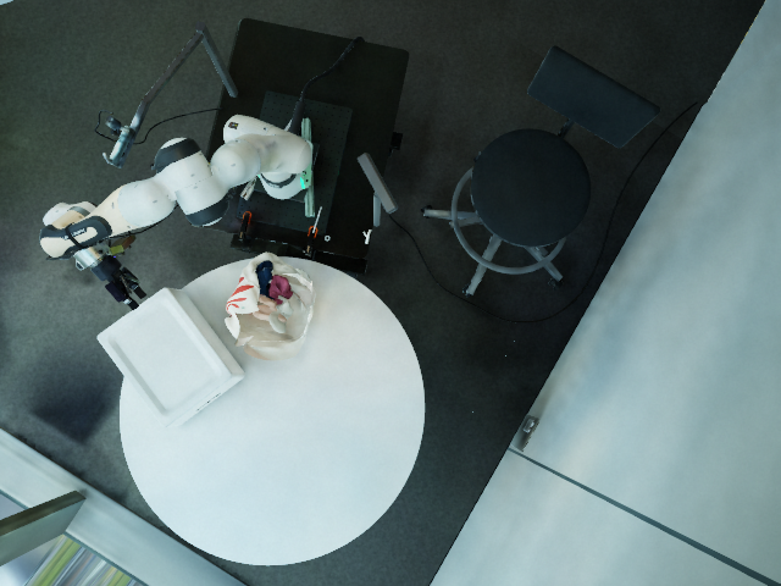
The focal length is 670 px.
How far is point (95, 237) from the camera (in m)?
1.662
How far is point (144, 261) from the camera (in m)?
3.008
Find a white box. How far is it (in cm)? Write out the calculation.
Location: (149, 344)
Edge pixels: (131, 385), (210, 327)
Apparent span = sqrt((210 - 131)^2 + (385 - 327)^2) = 98 px
Actual span: about 30.2 cm
Depth = focal length * actual span / apparent span = 670 * 30.2 / 98 = 206.5 cm
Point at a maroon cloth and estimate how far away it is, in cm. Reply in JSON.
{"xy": [281, 286], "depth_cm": 212.5}
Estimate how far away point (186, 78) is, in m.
3.116
